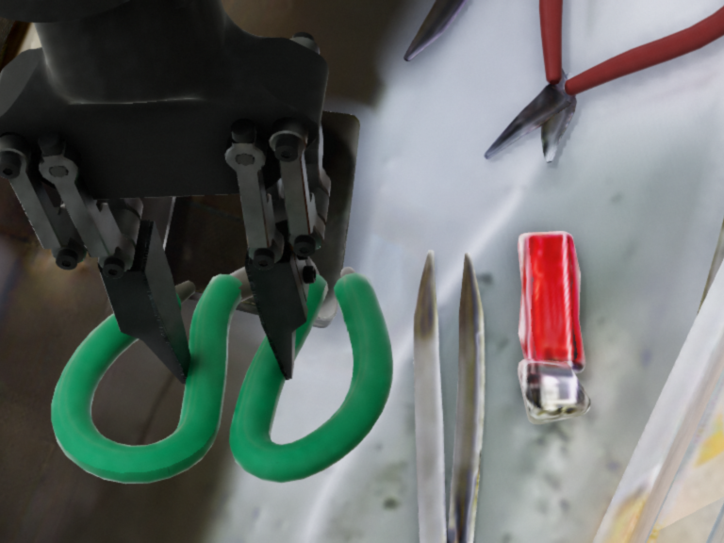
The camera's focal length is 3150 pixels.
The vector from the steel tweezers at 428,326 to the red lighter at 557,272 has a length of 5.4 centimeters.
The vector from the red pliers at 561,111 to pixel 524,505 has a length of 15.8 centimeters.
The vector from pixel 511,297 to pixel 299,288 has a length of 32.5 centimeters.
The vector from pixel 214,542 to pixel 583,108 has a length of 22.7 centimeters.
